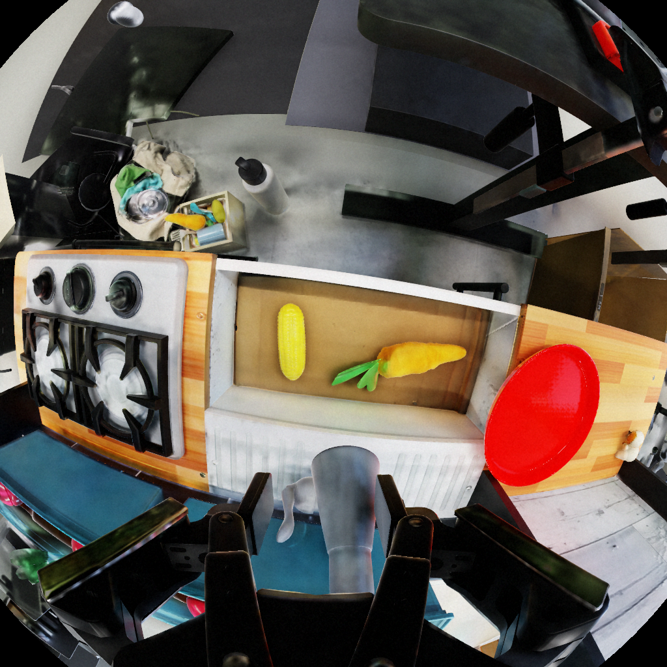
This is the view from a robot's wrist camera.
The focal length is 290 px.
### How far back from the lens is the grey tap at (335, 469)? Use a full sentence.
Along the camera's viewing axis, the grey tap at (335, 469) is 14 cm out.

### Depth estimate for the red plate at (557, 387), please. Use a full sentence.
The camera is separated from the red plate at (557, 387) by 27 cm.

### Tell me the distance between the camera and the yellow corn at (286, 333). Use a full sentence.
The yellow corn at (286, 333) is at a depth of 33 cm.

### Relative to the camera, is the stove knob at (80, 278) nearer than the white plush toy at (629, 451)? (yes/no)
Yes

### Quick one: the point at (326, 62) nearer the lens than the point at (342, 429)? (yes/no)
No

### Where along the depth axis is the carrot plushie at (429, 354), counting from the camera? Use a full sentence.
The photo places the carrot plushie at (429, 354) at a depth of 33 cm.

